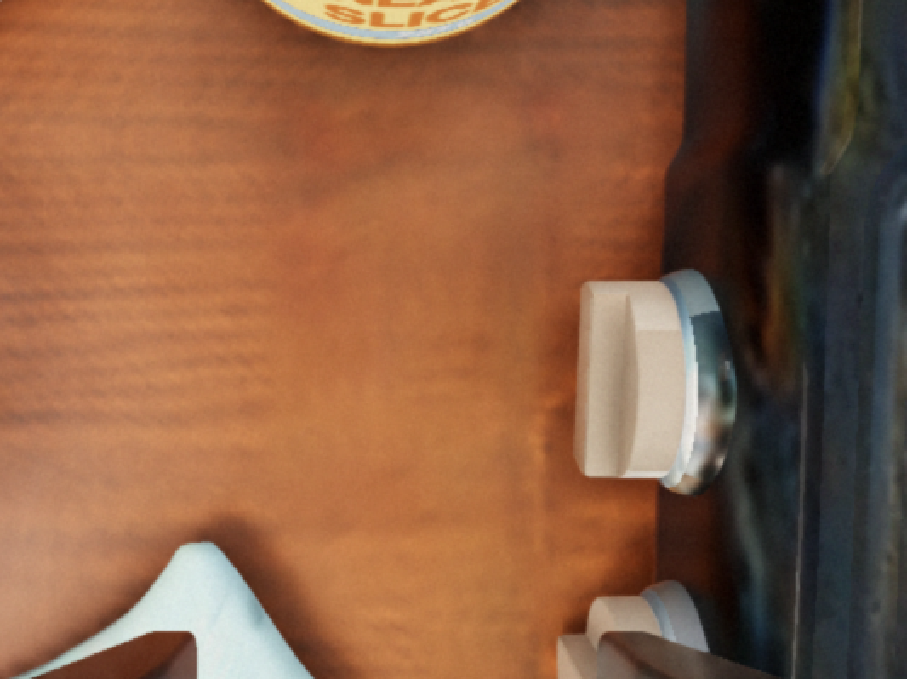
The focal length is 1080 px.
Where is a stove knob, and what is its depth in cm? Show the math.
Location: (618, 436)
Opposite edges: (627, 478), (636, 280)
Span in pixels = sqrt((636 - 627)^2 + (478 - 280)^2) = 198 px
Actual span ≈ 2.8 cm
Distance from the camera = focal length * actual span / span in pixels = 1080 * 2.8 / 198 = 15.3 cm
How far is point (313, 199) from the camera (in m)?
0.176
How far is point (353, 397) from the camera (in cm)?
17.9
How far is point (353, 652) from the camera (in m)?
0.183
